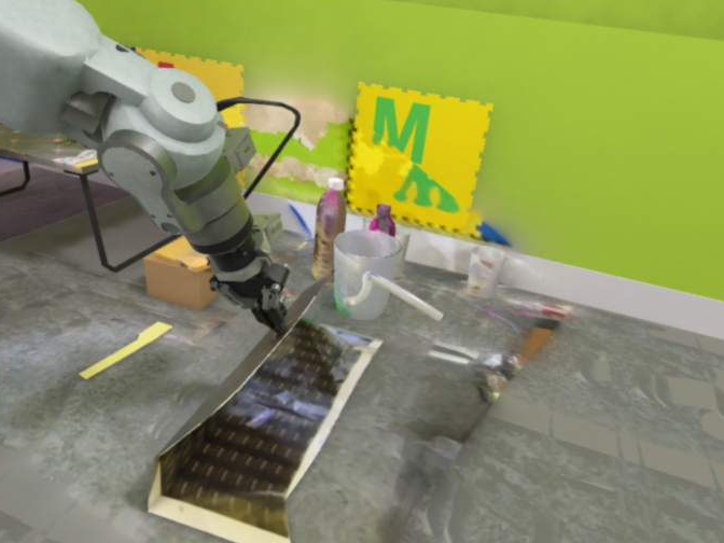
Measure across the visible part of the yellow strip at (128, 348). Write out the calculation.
Actual span ~ 15.9 cm
Endpoints: (84, 378), (165, 324)
Span in the image = sqrt((165 - 84)**2 + (378 - 324)**2) = 97 px
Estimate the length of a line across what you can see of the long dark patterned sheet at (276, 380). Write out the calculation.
Actual span ~ 37.8 cm
Endpoints: (210, 534), (321, 279)
Span in the image = sqrt((321 - 210)**2 + (534 - 279)**2) = 278 px
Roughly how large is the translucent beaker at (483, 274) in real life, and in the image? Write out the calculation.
Actual span ~ 12.0 cm
Endpoints: (478, 297), (490, 246)
Span in the image = sqrt((490 - 478)**2 + (297 - 246)**2) = 52 px
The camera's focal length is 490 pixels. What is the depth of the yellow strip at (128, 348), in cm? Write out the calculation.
Distance from the camera = focal length * actual span / span in the image = 490 * 15.9 / 97 = 80.3 cm
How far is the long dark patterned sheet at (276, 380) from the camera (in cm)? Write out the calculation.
Distance from the camera = focal length * actual span / span in the image = 490 * 37.8 / 278 = 66.6 cm
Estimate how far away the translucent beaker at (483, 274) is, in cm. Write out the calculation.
Distance from the camera = focal length * actual span / span in the image = 490 * 12.0 / 52 = 113.1 cm
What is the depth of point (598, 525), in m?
0.601
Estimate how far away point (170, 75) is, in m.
0.388
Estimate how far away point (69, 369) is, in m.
0.735
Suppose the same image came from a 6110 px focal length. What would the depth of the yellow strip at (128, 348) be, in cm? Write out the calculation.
Distance from the camera = focal length * actual span / span in the image = 6110 * 15.9 / 97 = 1001.5 cm
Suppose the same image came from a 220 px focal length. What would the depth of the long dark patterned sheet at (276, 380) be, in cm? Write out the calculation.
Distance from the camera = focal length * actual span / span in the image = 220 * 37.8 / 278 = 29.9 cm
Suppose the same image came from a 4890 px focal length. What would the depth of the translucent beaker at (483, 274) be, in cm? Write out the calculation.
Distance from the camera = focal length * actual span / span in the image = 4890 * 12.0 / 52 = 1128.5 cm
